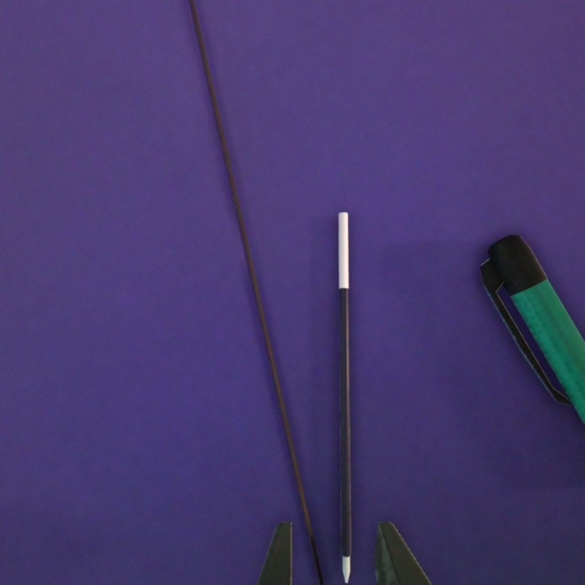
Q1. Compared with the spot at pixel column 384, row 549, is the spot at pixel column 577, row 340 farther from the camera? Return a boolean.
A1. true

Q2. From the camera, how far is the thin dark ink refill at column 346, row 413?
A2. I'd say 0.136 metres.

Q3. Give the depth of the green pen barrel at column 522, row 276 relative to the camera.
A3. 0.134 metres from the camera.

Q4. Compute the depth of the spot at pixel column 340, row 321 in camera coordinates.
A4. Maybe 0.141 metres.

